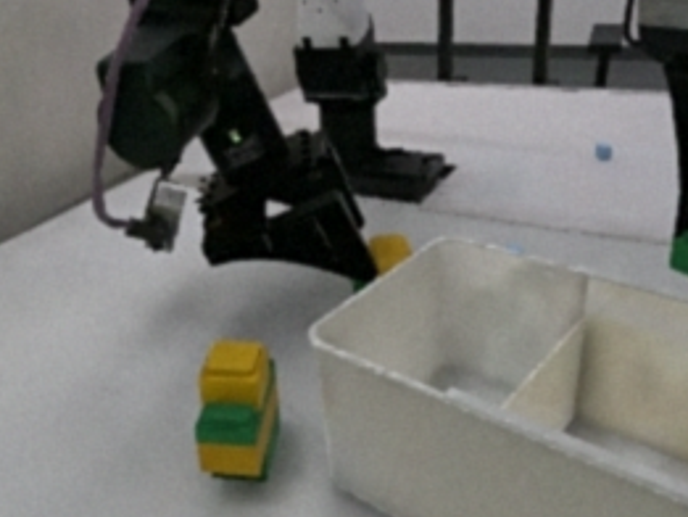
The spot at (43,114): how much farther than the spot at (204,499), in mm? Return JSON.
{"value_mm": 373}

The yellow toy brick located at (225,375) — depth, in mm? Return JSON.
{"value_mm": 377}

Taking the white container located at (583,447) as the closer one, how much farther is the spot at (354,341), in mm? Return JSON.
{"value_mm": 108}

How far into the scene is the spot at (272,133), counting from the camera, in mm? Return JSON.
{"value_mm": 505}

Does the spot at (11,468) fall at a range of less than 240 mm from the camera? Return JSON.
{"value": false}

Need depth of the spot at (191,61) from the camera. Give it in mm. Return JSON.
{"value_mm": 442}

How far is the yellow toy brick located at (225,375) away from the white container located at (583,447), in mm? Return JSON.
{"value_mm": 175}

